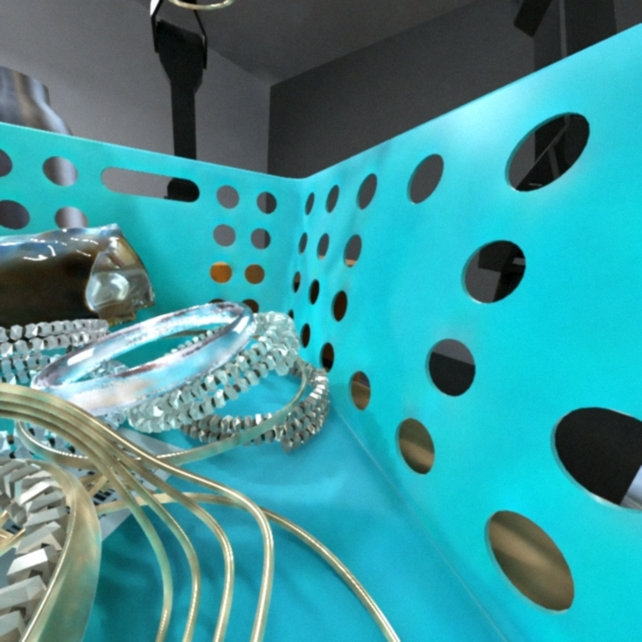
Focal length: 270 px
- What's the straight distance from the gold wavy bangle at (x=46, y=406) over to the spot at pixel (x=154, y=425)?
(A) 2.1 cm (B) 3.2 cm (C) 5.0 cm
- (B)
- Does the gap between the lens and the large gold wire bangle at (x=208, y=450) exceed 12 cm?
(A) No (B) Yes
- (A)
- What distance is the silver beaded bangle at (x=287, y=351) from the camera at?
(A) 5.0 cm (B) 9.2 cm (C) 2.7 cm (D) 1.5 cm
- (B)
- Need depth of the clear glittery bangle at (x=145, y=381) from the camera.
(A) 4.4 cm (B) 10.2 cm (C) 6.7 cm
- (C)
